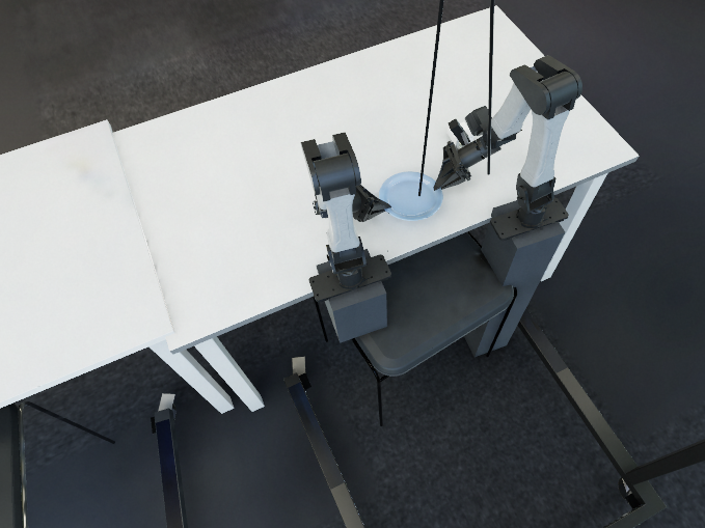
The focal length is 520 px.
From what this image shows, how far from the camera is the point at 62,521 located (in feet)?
5.892

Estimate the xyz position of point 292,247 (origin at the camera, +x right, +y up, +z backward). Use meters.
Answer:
(-0.160, 0.043, -1.415)

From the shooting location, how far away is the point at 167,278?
1.389 metres

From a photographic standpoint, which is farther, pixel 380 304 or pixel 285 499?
pixel 285 499

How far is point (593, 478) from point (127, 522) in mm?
1612

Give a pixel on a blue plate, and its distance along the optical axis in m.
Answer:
[412, 207], 1.423 m

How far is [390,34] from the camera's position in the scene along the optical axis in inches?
118.89

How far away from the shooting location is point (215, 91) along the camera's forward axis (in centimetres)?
285.9

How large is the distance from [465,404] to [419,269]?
0.659m

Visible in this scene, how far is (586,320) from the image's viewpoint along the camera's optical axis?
80.60 inches

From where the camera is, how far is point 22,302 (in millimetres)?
1366

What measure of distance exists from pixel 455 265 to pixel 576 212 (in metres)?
0.520

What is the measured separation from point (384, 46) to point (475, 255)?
0.804 metres

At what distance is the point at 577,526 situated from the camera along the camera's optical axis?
1.669m

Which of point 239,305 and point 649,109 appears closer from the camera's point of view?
point 239,305

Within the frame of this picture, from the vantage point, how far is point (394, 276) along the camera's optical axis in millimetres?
1541

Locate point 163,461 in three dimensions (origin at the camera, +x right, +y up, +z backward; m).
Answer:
(-0.631, -0.662, -1.748)

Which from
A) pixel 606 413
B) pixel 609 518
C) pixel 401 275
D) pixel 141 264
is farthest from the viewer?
pixel 606 413
